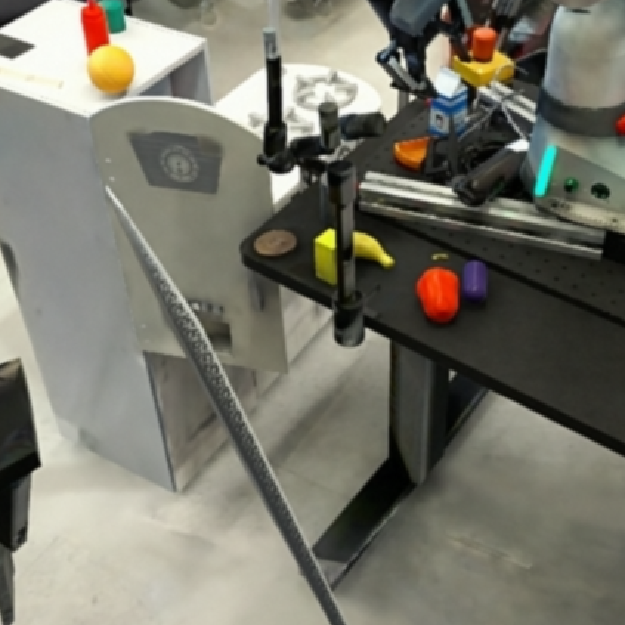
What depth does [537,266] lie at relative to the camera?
4.248 ft

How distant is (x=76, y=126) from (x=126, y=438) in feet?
2.29

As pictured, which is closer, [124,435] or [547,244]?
[547,244]

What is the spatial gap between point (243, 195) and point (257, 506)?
0.74 m

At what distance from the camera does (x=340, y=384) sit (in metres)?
2.15

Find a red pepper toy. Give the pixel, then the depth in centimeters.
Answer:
(445, 306), 121.9 centimeters

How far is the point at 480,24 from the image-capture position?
2.86 m

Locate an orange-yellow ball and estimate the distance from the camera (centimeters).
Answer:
[114, 64], 141.1 centimeters

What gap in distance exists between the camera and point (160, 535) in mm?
1898

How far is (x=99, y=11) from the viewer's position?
56.98 inches

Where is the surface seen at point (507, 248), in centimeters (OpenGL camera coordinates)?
(25.4, 8.3, -132.3)

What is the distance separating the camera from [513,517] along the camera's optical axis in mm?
1880

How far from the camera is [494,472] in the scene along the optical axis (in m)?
1.96

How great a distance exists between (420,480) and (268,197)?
737 millimetres

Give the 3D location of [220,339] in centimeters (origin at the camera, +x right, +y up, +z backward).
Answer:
(-14.6, -4.2, -166.9)

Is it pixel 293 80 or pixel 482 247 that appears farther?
pixel 293 80

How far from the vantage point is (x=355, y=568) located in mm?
1823

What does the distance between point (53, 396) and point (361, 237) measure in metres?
0.90

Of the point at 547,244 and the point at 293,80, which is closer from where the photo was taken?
the point at 547,244
